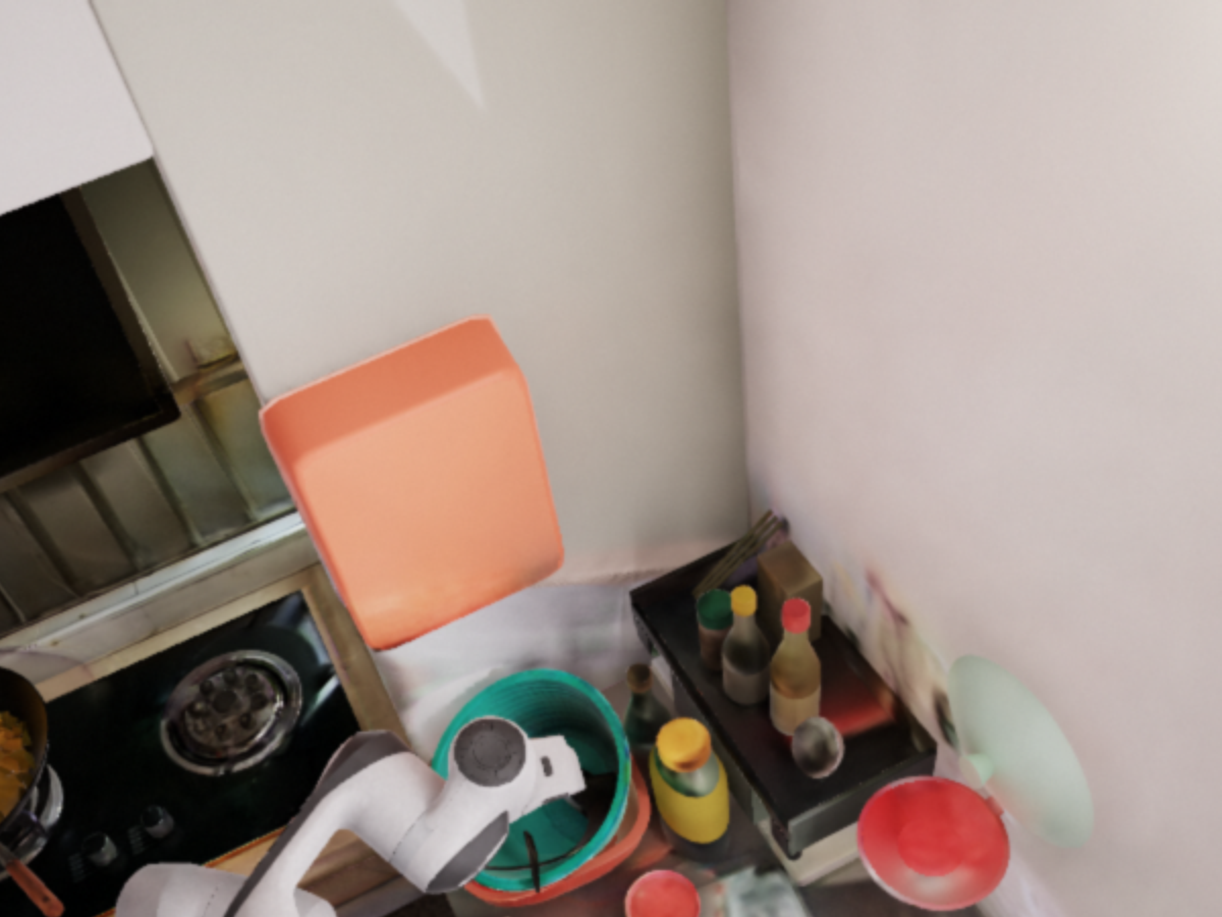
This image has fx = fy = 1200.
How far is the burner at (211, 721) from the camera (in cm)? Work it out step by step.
Actual size ≈ 23.4 cm
Opposite edges: (163, 746), (299, 678)
Size in pixels = √((299 - 163)² + (746 - 678)²) = 152 px
Depth = focal length × actual size / size in pixels = 1200 × 23.4 / 152 = 184.7 cm
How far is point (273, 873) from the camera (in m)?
1.08
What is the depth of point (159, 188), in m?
1.62
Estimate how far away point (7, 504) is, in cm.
184.1
